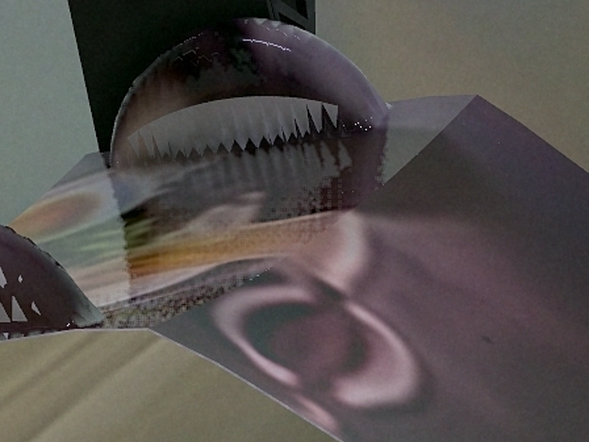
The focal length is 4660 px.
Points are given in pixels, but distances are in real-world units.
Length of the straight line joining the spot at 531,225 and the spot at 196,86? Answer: 47 millimetres.
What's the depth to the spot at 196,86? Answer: 560 millimetres.
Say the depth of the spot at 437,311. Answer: 513 millimetres.
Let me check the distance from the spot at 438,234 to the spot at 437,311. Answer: 18 millimetres.
